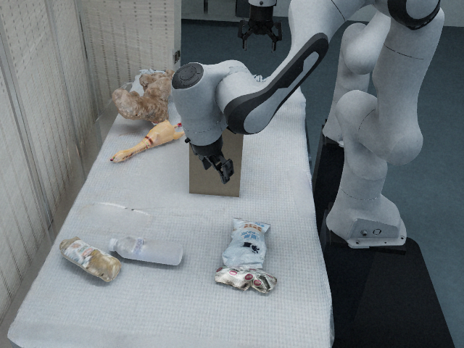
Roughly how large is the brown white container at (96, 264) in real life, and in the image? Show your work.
Actual size ~ 16.7 cm
Edges: (61, 242), (117, 274)
Size in pixels = sqrt((117 - 61)**2 + (274 - 242)**2) = 64 px
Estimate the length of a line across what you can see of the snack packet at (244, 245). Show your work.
Actual size ~ 10.0 cm
Edges: (230, 242), (267, 250)
Size in pixels = sqrt((267 - 230)**2 + (250 - 242)**2) = 38 px
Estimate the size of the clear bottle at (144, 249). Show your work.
Actual size ~ 18.2 cm
Edges: (113, 244), (181, 255)
Size in pixels = sqrt((181 - 113)**2 + (255 - 244)**2) = 69 px
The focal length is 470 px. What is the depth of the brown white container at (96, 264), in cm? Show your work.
Distance from the camera = focal length * actual size / size in pixels = 470 * 16.7 / 64 = 122.6 cm
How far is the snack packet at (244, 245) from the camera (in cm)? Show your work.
Distance from the camera = focal length * actual size / size in pixels = 470 * 10.0 / 38 = 123.7 cm
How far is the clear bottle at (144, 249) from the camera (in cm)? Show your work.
Distance from the camera = focal length * actual size / size in pixels = 470 * 18.2 / 69 = 124.0 cm
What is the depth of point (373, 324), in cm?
178.1
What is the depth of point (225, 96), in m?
0.960
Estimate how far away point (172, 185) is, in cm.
149.4
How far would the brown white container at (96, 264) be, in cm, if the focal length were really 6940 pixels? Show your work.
Distance from the camera = focal length * actual size / size in pixels = 6940 * 16.7 / 64 = 1810.9 cm
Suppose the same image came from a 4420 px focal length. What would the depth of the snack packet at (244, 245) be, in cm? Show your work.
Distance from the camera = focal length * actual size / size in pixels = 4420 * 10.0 / 38 = 1163.2 cm
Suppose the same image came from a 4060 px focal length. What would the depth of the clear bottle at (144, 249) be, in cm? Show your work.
Distance from the camera = focal length * actual size / size in pixels = 4060 * 18.2 / 69 = 1070.9 cm
